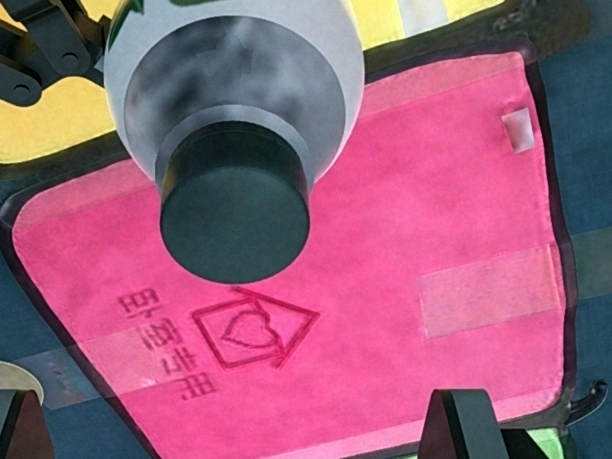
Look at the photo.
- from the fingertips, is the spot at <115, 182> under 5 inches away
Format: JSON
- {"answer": false}
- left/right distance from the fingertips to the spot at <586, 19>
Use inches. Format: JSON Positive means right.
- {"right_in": 5.9}
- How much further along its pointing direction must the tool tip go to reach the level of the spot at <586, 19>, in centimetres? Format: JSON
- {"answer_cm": 25.9}
